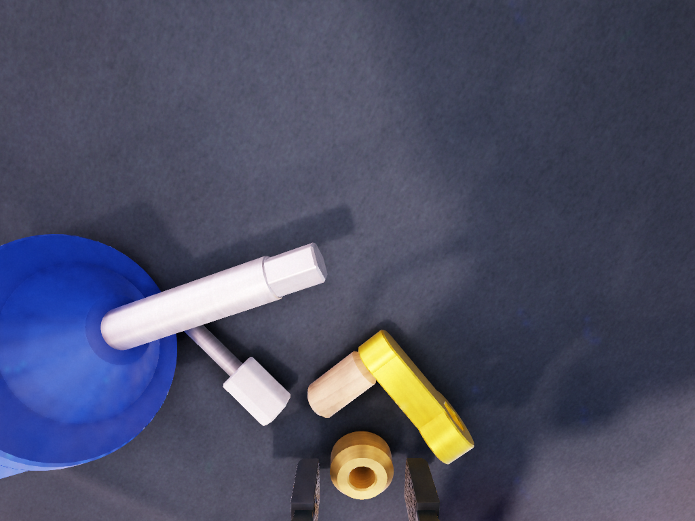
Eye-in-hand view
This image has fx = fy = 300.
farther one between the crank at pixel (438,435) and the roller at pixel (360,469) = roller
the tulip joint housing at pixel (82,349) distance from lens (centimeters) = 7.4
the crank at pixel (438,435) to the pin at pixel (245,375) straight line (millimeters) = 71
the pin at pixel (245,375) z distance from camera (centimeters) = 10.9
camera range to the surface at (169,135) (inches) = 4.1
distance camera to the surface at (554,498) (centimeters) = 13.5
